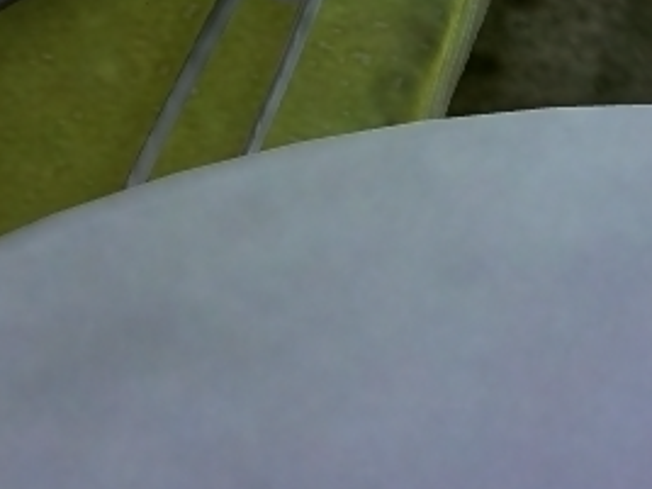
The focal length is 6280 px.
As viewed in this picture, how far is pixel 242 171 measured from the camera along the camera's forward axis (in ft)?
0.873

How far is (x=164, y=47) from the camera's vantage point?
1.994ft

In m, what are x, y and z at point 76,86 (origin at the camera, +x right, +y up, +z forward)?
(-0.024, 0.015, 0.604)

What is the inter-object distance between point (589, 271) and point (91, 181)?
0.334 meters

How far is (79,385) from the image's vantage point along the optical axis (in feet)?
0.849

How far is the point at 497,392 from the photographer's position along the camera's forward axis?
0.854 feet

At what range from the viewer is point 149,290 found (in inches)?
10.31

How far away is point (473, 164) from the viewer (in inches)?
10.53

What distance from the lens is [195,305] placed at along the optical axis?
0.262 meters

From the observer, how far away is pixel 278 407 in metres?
0.259

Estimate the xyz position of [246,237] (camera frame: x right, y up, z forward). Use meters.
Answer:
(-0.003, 0.000, 0.264)

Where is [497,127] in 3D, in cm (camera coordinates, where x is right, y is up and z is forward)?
(0.7, 0.5, 26.9)

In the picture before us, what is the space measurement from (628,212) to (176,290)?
0.065 ft

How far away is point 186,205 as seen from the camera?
0.265 meters
